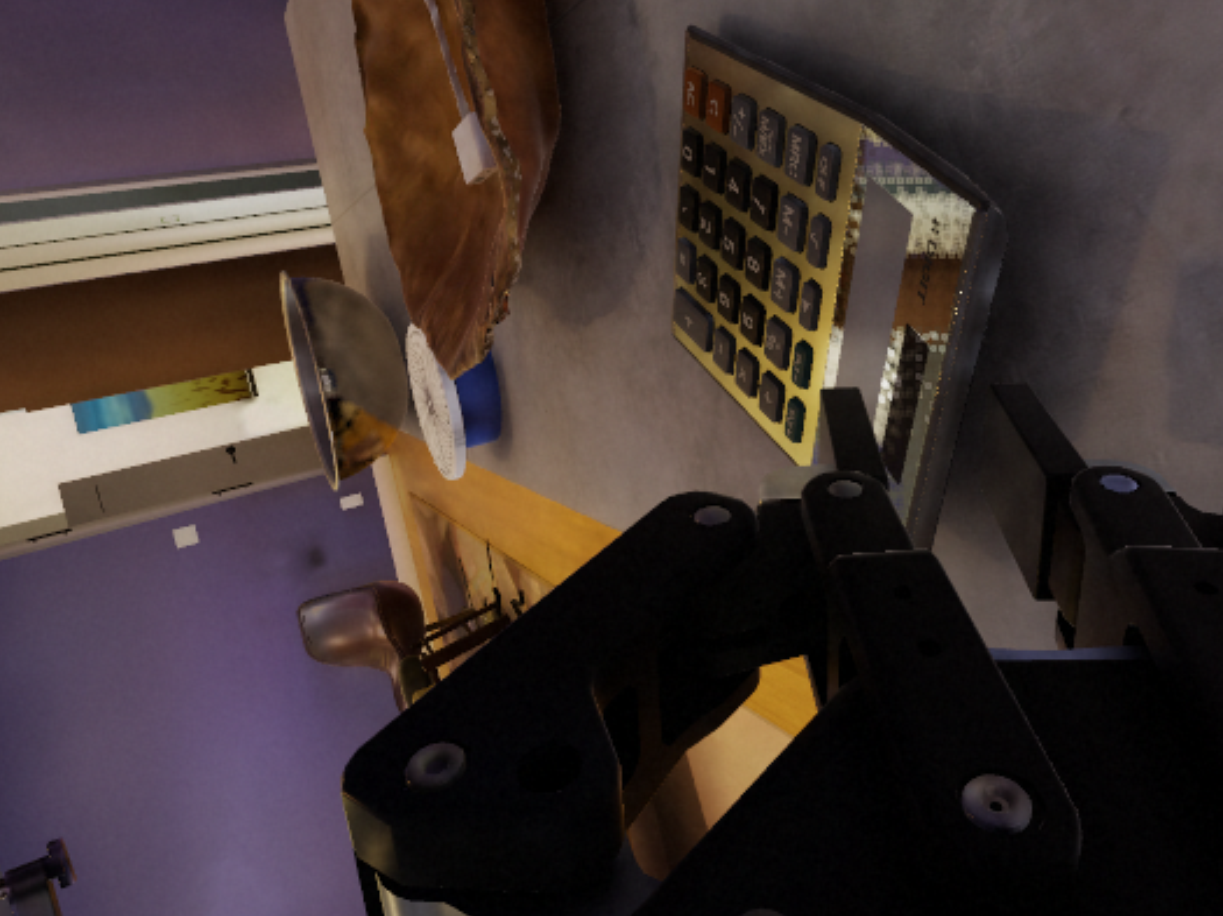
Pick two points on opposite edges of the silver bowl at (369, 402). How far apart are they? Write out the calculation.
True size ≈ 16.0 cm
Edge pixels: (327, 280), (372, 461)
Size in the image = √((372 − 327)² + (461 − 280)²) = 187 px
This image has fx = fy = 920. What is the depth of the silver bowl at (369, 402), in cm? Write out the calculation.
Depth = focal length × true size / size in the image = 920 × 16.0 / 187 = 78.7 cm
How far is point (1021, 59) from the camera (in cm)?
18.0
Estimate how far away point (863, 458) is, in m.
0.138
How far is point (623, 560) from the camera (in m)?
0.108
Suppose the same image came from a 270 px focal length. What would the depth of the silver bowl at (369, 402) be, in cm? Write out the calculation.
Depth = focal length × true size / size in the image = 270 × 16.0 / 187 = 23.1 cm
